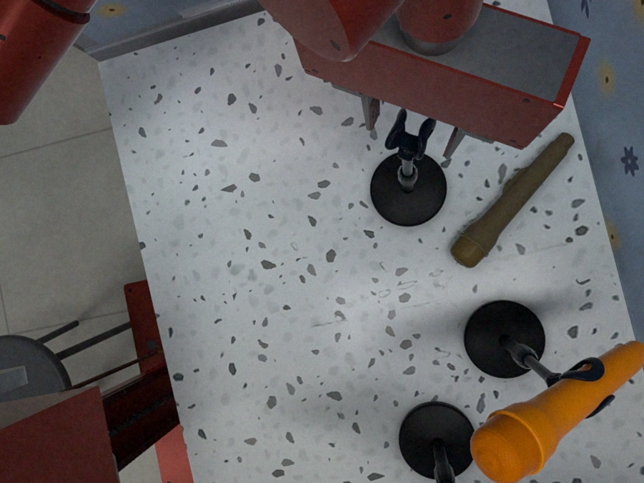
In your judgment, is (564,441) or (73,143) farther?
(73,143)

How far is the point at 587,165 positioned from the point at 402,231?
10.95 inches

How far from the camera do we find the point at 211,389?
2.555 ft

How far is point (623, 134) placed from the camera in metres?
0.593

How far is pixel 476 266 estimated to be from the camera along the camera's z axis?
71.7 centimetres

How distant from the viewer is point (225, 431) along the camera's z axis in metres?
0.774

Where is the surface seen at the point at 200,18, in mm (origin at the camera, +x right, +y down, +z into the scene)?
(-213, -393, 867)

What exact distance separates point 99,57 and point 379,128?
55.2 centimetres

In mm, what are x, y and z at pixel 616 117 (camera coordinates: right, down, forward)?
(364, -153, 600)

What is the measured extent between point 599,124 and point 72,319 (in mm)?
1611

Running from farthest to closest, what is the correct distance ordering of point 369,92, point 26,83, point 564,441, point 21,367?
point 564,441
point 21,367
point 26,83
point 369,92

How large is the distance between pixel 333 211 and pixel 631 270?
1.384 feet

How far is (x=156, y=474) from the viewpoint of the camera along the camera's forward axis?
62.14 inches

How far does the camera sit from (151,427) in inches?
42.07

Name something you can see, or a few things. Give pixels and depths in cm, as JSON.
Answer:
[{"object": "black stand", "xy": [394, 186], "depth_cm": 71.8}, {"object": "brown microphone", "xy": [500, 213], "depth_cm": 67.4}, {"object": "orange microphone", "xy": [507, 437], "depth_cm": 34.7}]

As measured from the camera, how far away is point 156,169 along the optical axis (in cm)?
79.9

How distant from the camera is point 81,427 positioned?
0.463 m

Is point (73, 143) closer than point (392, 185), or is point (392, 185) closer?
point (392, 185)
